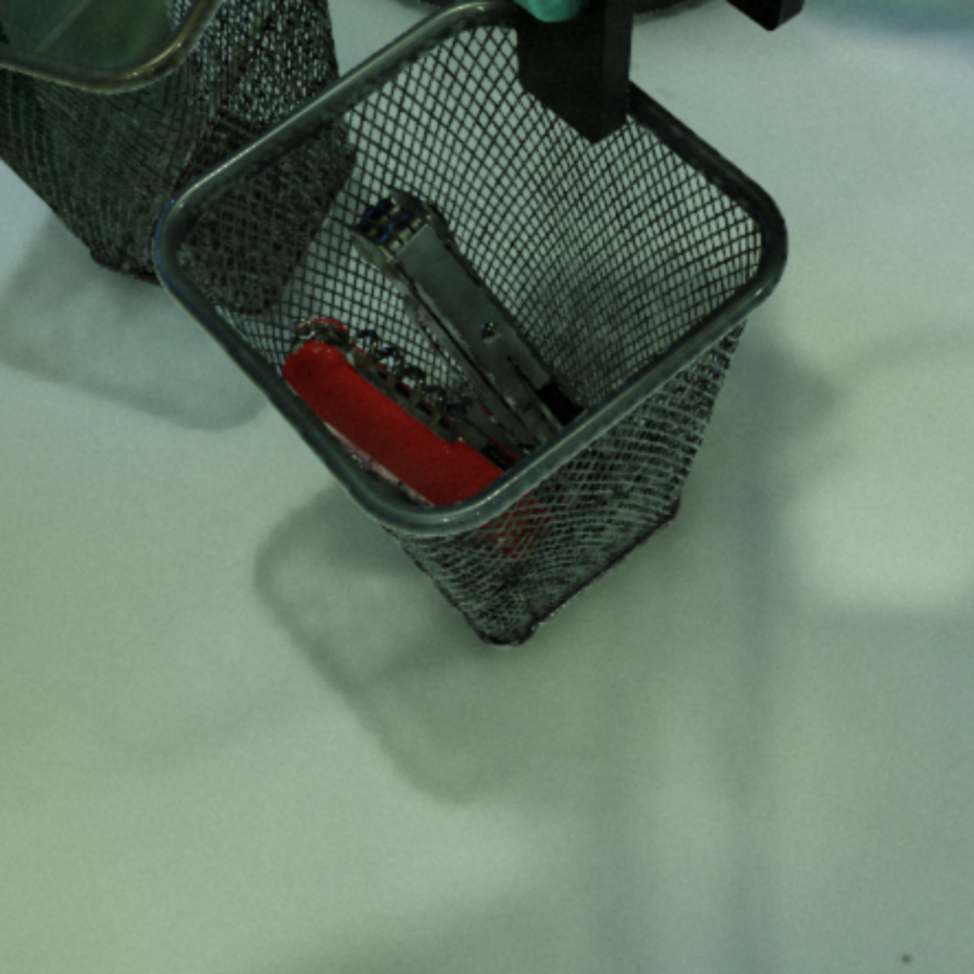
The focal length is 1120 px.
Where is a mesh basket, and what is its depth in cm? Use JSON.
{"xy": [427, 548], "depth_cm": 22.7}
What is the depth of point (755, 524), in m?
0.31
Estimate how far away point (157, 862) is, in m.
0.29
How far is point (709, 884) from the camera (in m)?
0.27
